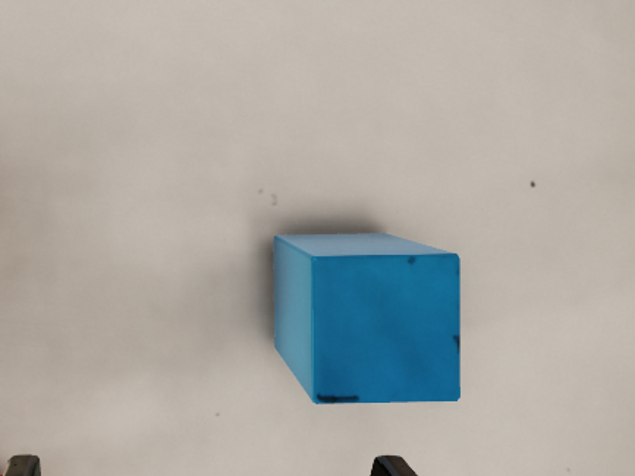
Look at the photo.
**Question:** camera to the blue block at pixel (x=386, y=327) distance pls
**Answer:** Roughly 185 millimeters.

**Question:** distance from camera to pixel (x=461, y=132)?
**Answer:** Roughly 240 millimeters.

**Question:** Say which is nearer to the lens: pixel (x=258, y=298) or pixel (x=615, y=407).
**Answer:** Pixel (x=258, y=298).

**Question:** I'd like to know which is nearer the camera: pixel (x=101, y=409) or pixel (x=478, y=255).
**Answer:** Pixel (x=101, y=409).

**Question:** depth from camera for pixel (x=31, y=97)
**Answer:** Roughly 172 millimeters.

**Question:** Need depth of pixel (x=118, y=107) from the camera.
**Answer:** Roughly 186 millimeters.

